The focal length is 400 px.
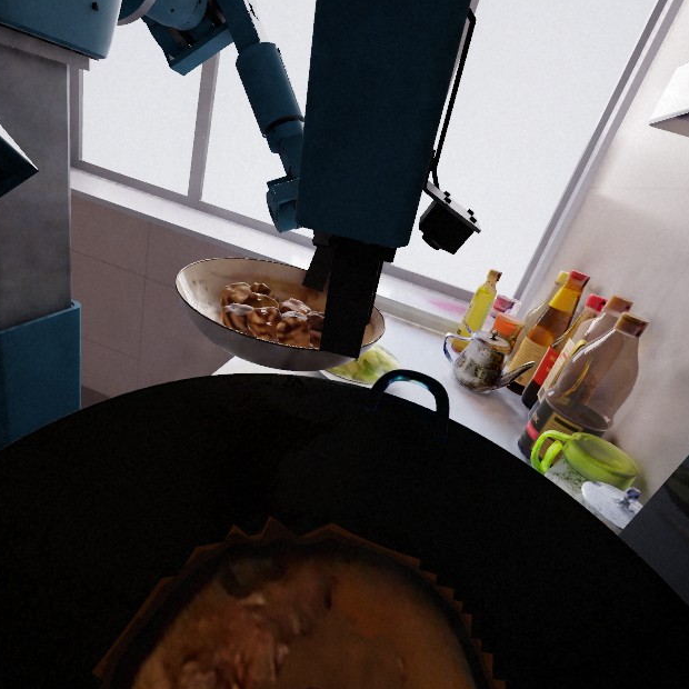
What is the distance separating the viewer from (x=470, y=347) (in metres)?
0.819

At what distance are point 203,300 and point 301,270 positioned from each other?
0.119 metres

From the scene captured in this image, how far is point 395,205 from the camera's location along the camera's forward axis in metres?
0.144

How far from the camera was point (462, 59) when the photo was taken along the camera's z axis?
0.188 metres

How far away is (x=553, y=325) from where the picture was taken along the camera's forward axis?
0.810 metres

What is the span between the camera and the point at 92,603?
0.208m

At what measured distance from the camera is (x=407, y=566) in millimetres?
307

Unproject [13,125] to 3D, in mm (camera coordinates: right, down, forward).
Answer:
(-350, -233, 424)

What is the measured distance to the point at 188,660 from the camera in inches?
8.64

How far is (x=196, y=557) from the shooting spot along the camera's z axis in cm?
25.9

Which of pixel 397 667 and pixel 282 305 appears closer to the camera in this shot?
pixel 397 667

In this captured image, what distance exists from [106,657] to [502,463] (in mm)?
291

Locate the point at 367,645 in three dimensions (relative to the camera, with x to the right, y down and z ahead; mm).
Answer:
(15, 194, 261)

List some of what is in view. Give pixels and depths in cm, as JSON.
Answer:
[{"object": "sauce bottle", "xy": [583, 392], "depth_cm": 58.1}, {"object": "metal pot", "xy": [478, 369], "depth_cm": 80.1}]

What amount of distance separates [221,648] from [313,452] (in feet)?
0.469

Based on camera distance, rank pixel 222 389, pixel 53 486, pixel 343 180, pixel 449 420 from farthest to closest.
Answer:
pixel 449 420, pixel 222 389, pixel 53 486, pixel 343 180

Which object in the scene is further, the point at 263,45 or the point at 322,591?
the point at 263,45

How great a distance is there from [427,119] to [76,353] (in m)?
0.657
